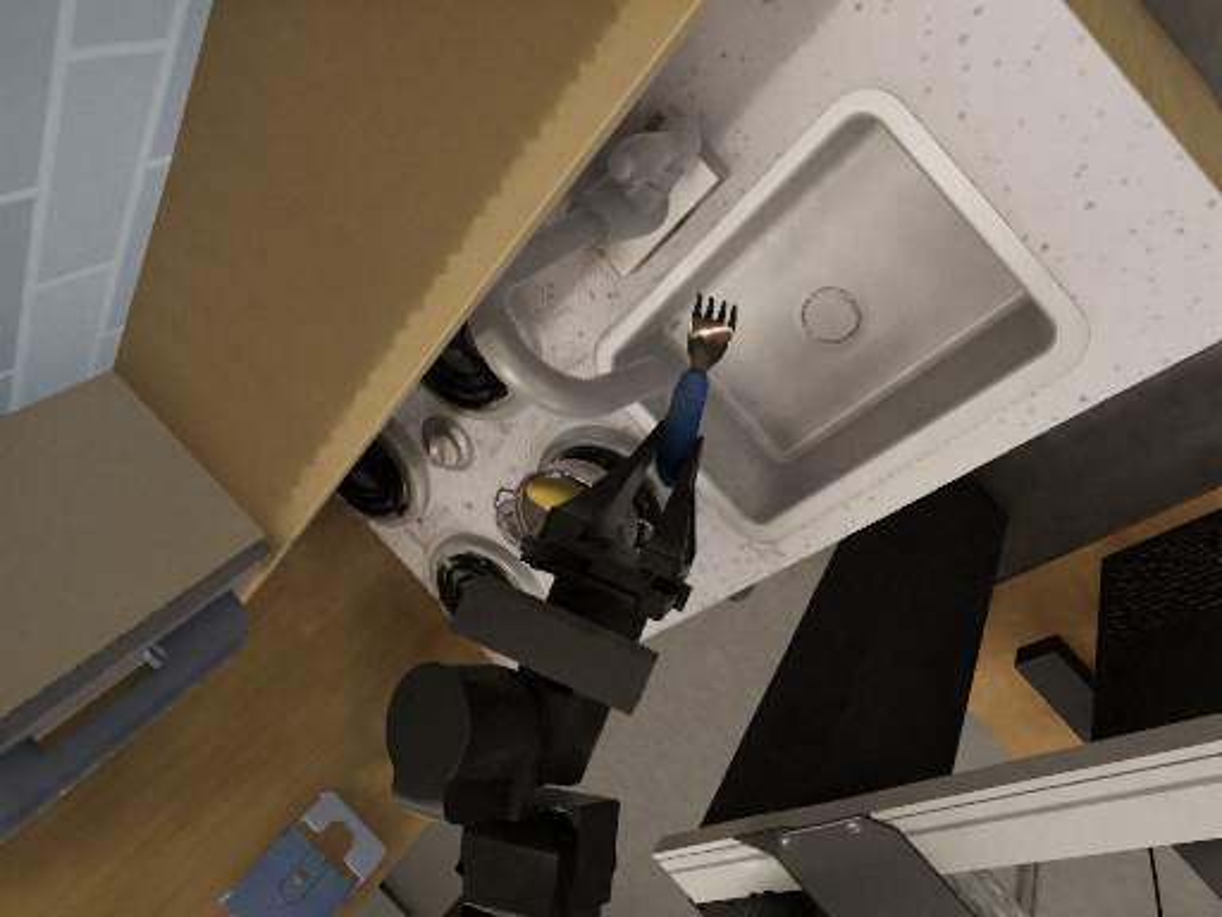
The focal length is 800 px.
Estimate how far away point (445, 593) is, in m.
0.78
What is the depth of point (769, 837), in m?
0.63
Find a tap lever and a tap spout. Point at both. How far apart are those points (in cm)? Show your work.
Tap lever: pixel (652, 156), depth ≈ 38.0 cm
Tap spout: pixel (528, 371), depth ≈ 34.1 cm
Offset across the image ≈ 11.9 cm
Depth offset = 38.0 - 34.1 = 3.9 cm
Straight-line distance = sqrt(offset across the image^2 + depth offset^2) = sqrt(11.9^2 + 3.9^2) = 12.5 cm
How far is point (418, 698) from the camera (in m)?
0.38
